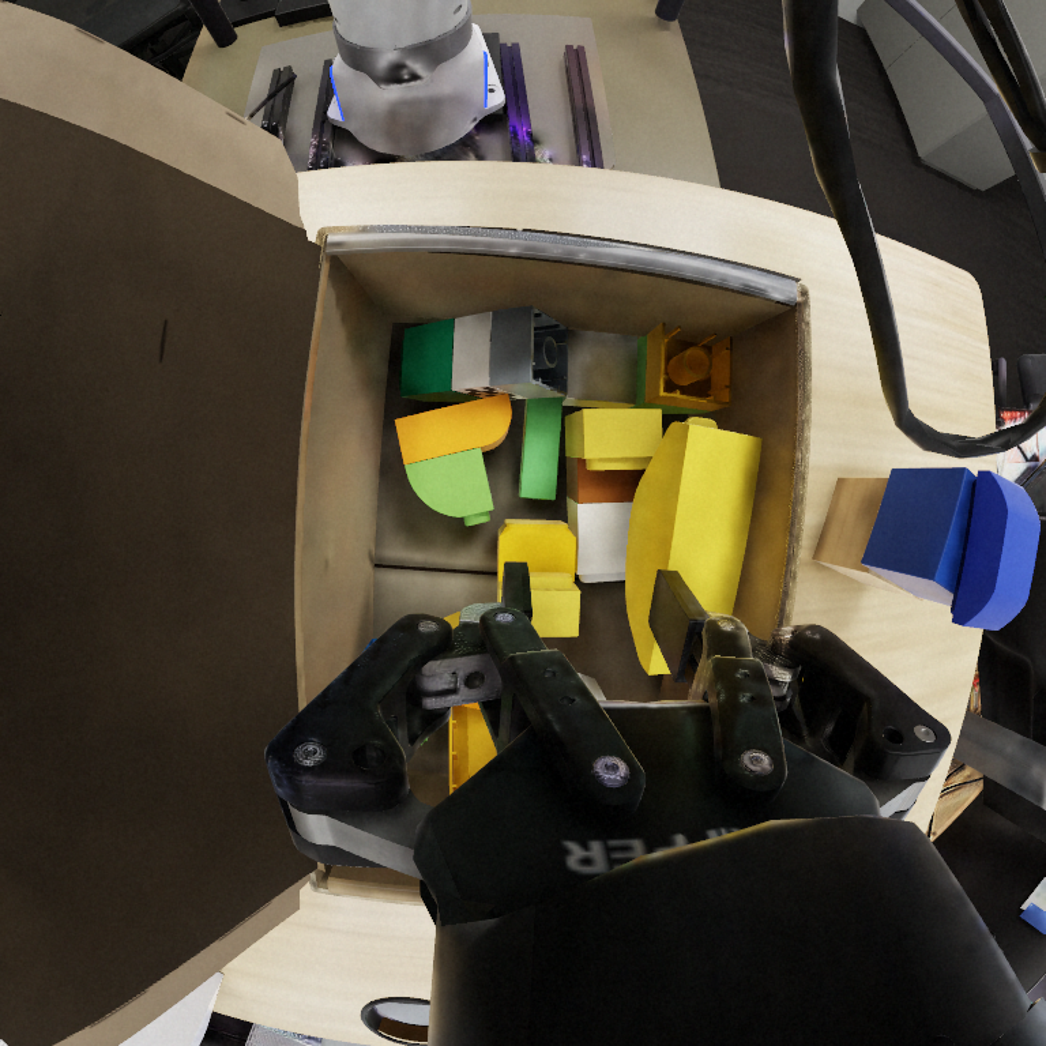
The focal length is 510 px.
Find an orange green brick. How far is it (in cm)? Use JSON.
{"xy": [443, 439], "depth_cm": 20.6}
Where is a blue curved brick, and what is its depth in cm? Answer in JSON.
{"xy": [1000, 500], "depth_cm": 13.8}
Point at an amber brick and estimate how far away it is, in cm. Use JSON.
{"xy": [676, 376], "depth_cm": 20.1}
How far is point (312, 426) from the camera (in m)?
0.146
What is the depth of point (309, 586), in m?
0.154
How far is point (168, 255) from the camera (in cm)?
8.6
